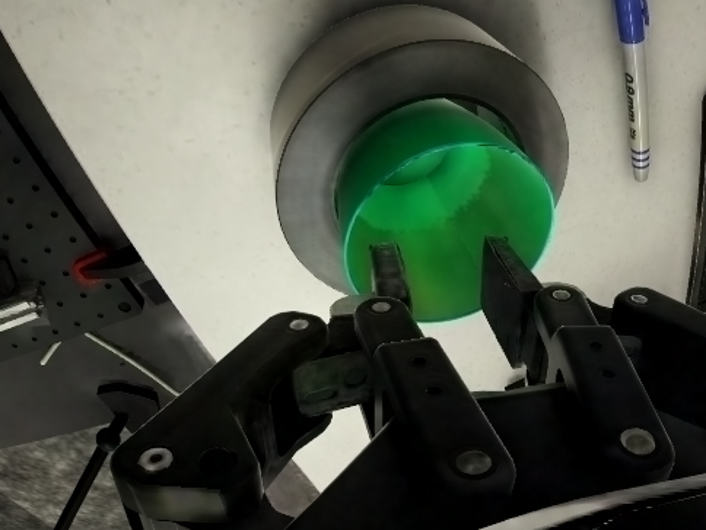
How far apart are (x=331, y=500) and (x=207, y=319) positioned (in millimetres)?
241

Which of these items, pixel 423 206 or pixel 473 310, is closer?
pixel 473 310

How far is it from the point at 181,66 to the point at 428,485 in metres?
0.20

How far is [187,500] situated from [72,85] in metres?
0.20

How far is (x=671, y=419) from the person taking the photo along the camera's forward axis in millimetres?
87

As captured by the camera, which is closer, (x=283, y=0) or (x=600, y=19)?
(x=283, y=0)

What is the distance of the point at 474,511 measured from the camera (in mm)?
71

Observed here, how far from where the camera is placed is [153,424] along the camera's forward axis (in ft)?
0.29

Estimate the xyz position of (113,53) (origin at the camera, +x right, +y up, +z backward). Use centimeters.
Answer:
(-9.7, 8.5, -20.6)

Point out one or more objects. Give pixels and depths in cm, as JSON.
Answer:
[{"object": "tape roll", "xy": [314, 92], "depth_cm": 18.7}, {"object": "marker", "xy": [635, 51], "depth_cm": 23.2}]

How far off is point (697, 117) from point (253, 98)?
244mm

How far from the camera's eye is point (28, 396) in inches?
20.42

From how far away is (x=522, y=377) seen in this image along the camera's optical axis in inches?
15.44

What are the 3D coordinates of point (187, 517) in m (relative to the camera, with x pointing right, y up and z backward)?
(-0.024, -0.039, -0.079)

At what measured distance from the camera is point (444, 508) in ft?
0.24

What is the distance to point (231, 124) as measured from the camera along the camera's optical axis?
0.24m

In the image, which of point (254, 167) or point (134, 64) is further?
point (254, 167)

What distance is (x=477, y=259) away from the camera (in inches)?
9.14
